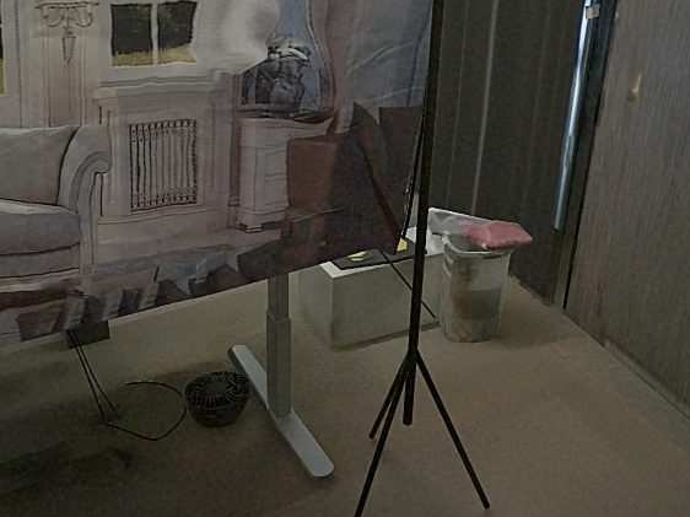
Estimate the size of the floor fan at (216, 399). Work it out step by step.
Physical span ≈ 19.8 cm
Opposite edges: (184, 404), (250, 395)
Span in pixels = √((250 - 184)² + (404 - 395)²) = 67 px
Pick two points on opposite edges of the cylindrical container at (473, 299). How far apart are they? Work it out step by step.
Physical span ≈ 45.0 cm
Opposite edges: (458, 342), (481, 218)
Span in pixels = √((481 - 458)² + (342 - 218)²) = 126 px
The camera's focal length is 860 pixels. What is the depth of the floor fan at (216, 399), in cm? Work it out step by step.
Distance = focal length × physical span / span in pixels = 860 × 19.8 / 67 = 254.1 cm
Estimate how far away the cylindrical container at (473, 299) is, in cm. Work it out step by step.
Distance = focal length × physical span / span in pixels = 860 × 45.0 / 126 = 307.1 cm
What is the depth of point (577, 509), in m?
2.428
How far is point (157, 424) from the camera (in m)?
2.646
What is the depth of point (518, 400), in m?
2.826
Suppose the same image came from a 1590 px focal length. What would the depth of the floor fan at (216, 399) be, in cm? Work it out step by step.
Distance = focal length × physical span / span in pixels = 1590 × 19.8 / 67 = 469.9 cm
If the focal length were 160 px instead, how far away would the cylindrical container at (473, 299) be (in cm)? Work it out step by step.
Distance = focal length × physical span / span in pixels = 160 × 45.0 / 126 = 57.1 cm
